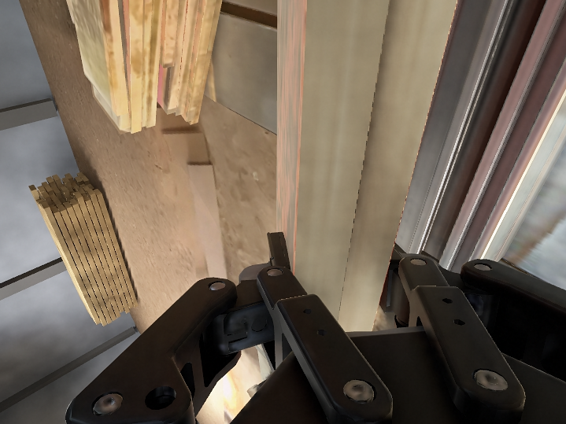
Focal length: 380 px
The vector from pixel (554, 383) to the wooden plank seen at (323, 57) has a length of 83mm.
From the look of it, the wooden plank seen at (323, 57) is 83mm from the camera.
The depth gap between pixel (373, 406) and the farther pixel (497, 61) is 182mm.
The distance of pixel (350, 37) from pixel (321, 79) is about 10mm.
In the depth comparison of pixel (499, 223) and pixel (554, 383), the closer one is pixel (554, 383).
The image puts pixel (350, 37) at a depth of 81mm.
The distance from pixel (497, 61) to pixel (373, 406) is 253mm.
